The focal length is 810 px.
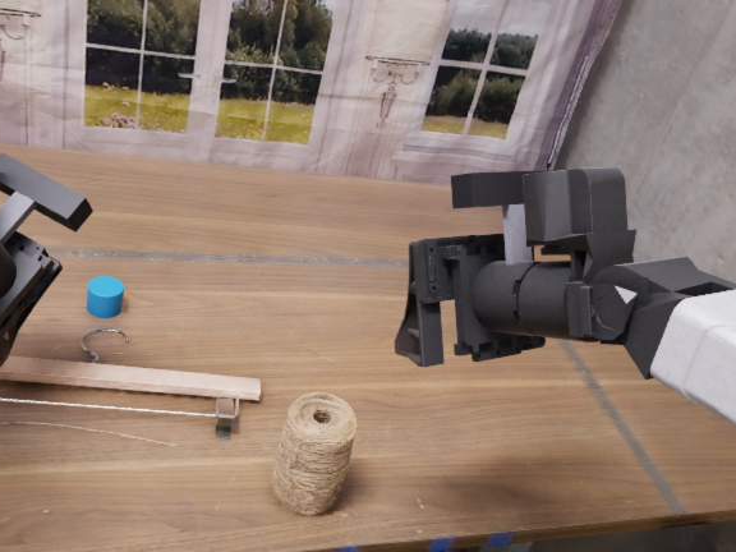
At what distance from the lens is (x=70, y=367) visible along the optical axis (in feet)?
2.860

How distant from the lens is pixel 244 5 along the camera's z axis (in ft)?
3.893

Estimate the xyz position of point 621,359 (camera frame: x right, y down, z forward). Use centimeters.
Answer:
(36.6, 12.1, 115.7)

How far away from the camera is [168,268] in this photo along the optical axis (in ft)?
3.526

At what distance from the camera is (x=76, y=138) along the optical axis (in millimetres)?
1249

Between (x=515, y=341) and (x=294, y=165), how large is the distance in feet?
2.608

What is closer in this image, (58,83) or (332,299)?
(332,299)

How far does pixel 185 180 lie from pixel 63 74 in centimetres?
22.5

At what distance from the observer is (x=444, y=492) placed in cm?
87.1

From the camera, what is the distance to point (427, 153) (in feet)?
4.726

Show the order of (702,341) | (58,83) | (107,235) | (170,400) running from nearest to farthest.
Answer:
(702,341) < (170,400) < (107,235) < (58,83)

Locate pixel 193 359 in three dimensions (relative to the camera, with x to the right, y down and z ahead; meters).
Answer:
(-0.200, 0.096, 0.947)

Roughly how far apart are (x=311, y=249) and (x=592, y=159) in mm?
617

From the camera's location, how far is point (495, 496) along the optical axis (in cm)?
88.4

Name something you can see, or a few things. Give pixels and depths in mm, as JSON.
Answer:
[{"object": "blue cylinder", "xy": [109, 297], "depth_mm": 952}]

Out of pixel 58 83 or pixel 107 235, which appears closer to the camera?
pixel 107 235

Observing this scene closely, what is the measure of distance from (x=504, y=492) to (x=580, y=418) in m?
0.191

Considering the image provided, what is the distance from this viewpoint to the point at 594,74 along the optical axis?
1.512 metres
